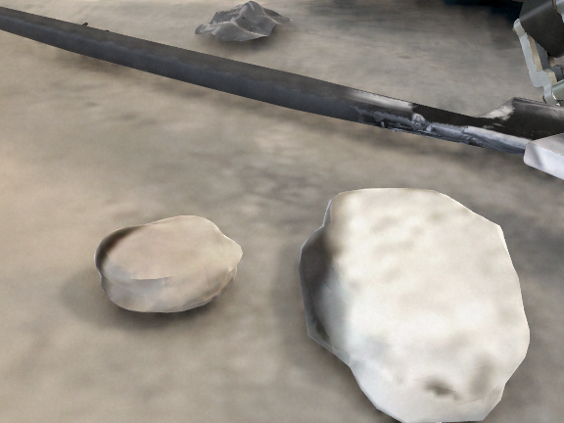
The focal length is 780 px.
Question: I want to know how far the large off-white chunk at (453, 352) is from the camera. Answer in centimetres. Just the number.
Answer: 35

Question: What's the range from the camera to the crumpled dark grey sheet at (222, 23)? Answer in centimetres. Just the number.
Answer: 81

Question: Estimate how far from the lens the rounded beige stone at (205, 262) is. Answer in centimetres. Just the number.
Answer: 39

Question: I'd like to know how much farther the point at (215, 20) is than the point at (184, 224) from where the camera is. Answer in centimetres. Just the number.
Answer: 41

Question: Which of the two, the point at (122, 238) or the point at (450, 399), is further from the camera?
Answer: point at (122, 238)

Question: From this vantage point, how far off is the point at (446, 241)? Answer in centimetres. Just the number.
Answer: 40

